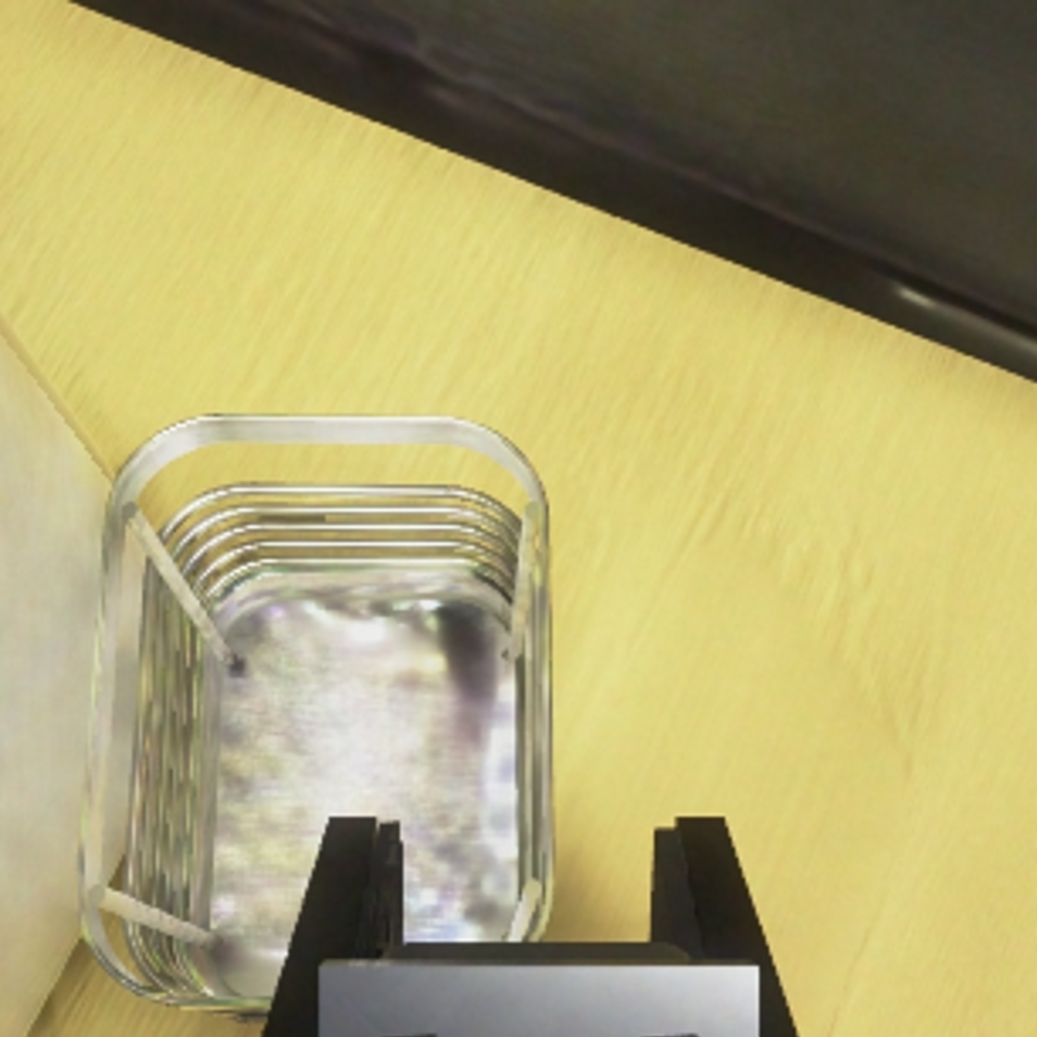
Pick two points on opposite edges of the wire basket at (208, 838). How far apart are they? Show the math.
Actual size ~ 8.5 cm
Edges: (88, 718), (552, 718)
Size in the image = 552 - 88 = 464 px
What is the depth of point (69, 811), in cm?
27.7
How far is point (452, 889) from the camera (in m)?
0.321
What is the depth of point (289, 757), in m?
0.329
